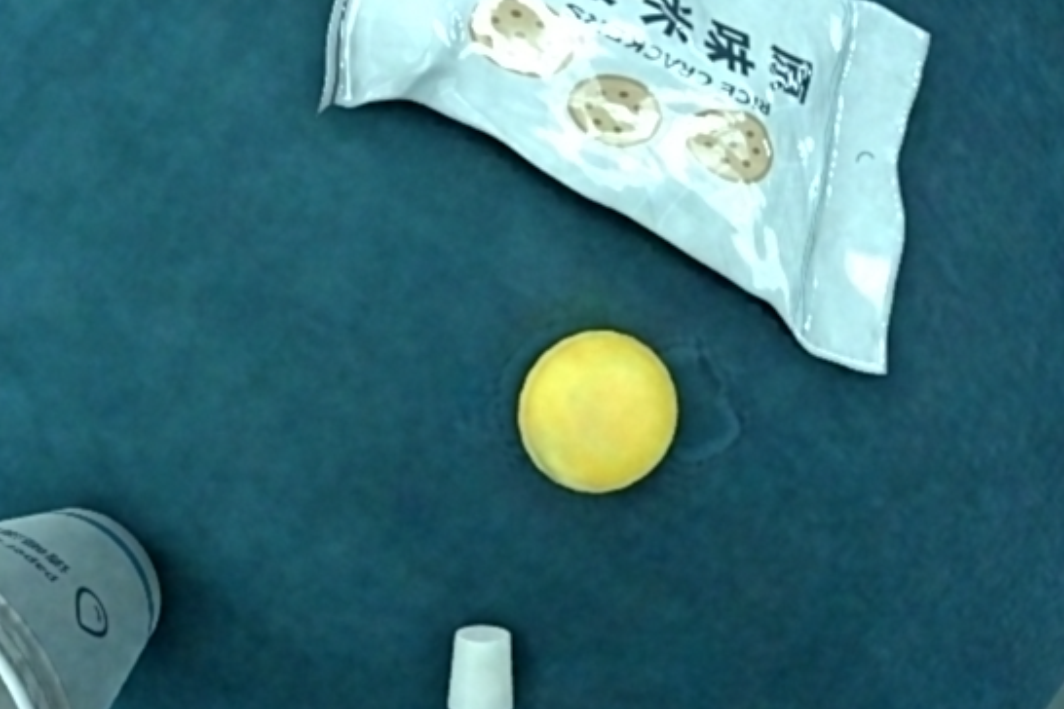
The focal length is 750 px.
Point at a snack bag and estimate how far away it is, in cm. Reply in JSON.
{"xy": [780, 127], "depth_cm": 19.6}
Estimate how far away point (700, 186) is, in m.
0.195
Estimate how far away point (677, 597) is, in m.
0.207
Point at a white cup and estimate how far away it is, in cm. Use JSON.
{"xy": [57, 618], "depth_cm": 13.4}
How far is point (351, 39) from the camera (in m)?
0.213
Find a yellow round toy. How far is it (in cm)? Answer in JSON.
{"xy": [599, 388], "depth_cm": 19.3}
